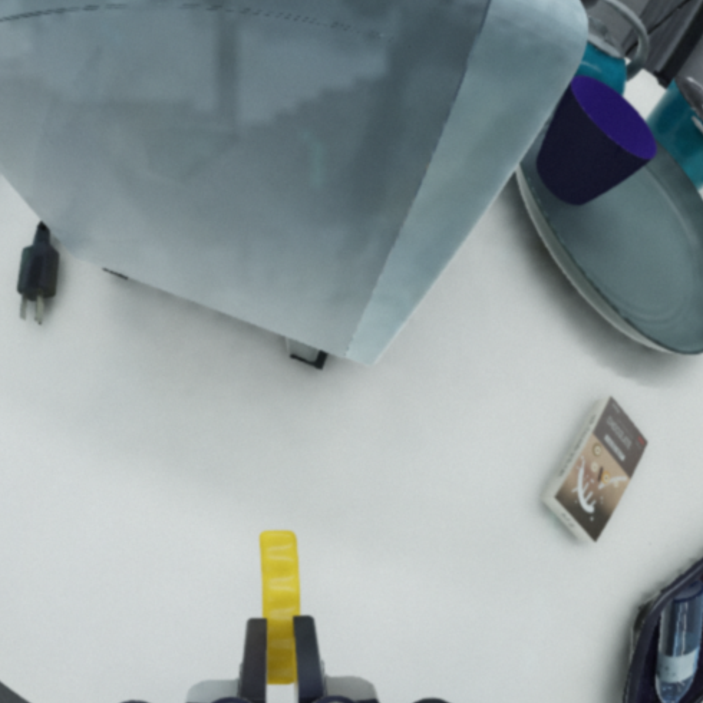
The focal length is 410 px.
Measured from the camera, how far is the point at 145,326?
8.63 inches

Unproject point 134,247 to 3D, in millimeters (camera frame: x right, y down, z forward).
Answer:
(-90, -45, 152)

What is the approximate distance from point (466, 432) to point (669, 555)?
8.46 inches

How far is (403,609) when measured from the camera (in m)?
0.197

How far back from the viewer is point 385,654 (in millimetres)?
188

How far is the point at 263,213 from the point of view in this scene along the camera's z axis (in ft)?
0.337

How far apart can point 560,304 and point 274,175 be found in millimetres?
243

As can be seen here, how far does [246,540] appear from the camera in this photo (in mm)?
196

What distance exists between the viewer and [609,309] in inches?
9.21

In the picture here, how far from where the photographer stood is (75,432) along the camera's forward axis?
195 millimetres

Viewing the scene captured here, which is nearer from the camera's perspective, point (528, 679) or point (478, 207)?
point (478, 207)

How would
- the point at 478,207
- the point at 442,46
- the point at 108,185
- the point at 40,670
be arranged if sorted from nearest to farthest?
1. the point at 442,46
2. the point at 478,207
3. the point at 108,185
4. the point at 40,670

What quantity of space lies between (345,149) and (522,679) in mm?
297

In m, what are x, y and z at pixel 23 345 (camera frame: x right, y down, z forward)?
(-0.207, -0.004, 0.202)

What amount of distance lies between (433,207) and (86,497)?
0.735ft

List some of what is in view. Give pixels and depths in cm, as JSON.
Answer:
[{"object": "small brown box", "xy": [600, 475], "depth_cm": 21.7}, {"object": "light blue toaster oven", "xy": [171, 39], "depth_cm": 5.4}]

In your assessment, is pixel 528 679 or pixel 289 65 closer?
pixel 289 65

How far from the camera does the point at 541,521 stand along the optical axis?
8.74 inches
